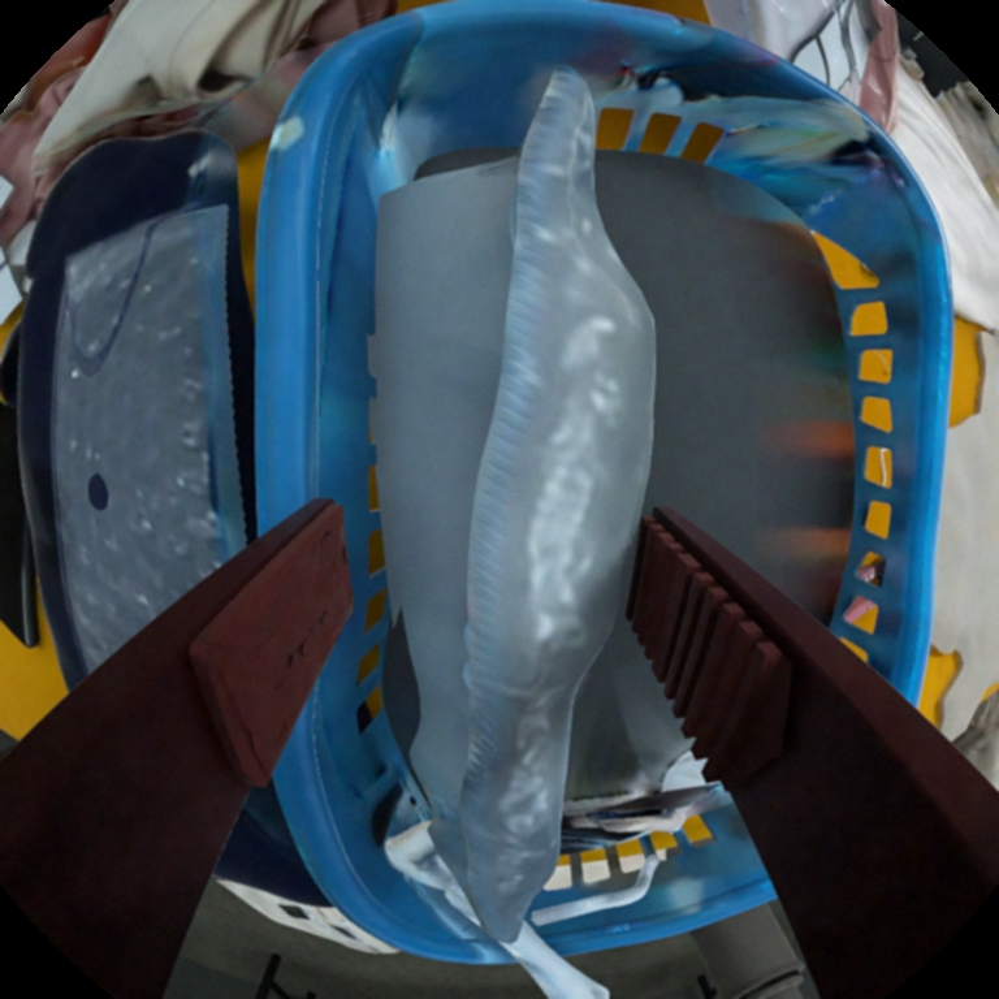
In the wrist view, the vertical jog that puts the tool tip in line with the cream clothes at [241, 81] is 17.1 centimeters up.
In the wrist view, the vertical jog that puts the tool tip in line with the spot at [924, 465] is 1.6 centimeters up.
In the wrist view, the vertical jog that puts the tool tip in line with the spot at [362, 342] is 4.1 centimeters up.
